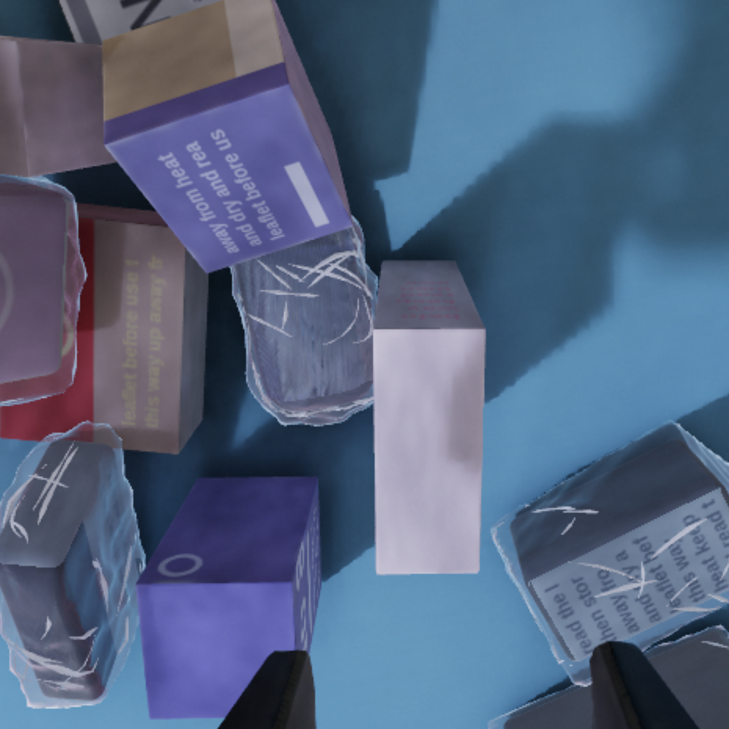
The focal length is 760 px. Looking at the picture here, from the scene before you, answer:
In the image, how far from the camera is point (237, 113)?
0.138m

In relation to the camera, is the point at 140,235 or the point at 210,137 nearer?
the point at 210,137

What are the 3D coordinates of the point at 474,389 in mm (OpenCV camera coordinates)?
(19, 4, 130)

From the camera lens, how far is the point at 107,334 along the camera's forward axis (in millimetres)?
179

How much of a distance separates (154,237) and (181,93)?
0.040 metres

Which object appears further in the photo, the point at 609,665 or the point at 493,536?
the point at 493,536

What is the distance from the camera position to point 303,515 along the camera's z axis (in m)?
0.192

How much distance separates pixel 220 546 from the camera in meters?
0.179

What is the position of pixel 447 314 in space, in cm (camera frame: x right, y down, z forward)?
(1.5, -0.9, 13.6)

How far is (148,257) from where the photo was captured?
173 millimetres

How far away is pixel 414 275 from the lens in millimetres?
174

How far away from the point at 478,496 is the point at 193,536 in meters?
0.079

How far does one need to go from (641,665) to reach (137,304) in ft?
0.432

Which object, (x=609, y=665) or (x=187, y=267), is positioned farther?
(x=187, y=267)

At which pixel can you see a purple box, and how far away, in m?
(198, 648), 0.170 m

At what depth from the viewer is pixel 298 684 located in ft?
0.292

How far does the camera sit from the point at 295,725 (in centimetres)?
8.7
